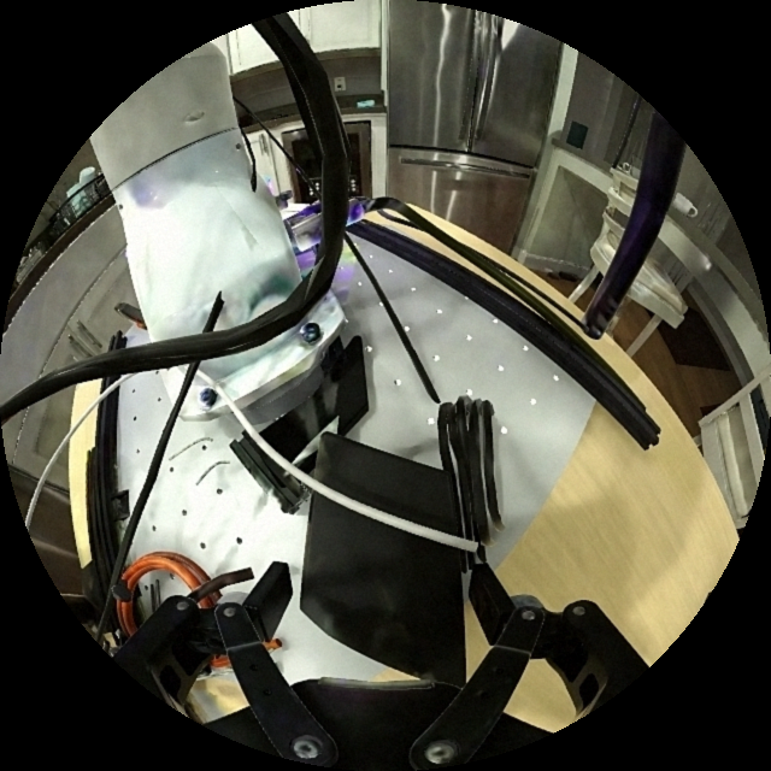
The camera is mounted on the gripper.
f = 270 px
From the wrist cam's viewpoint, getting the tool on the spot at pixel (422,437) means going up.
In its own frame, the gripper should go toward the spot at pixel (610,448) by 21.2cm to the right and 4.0cm up.
In the end effector's own frame, reaching the spot at pixel (196,558) takes a move of 13.5cm to the left, 3.0cm down and 2.0cm forward.
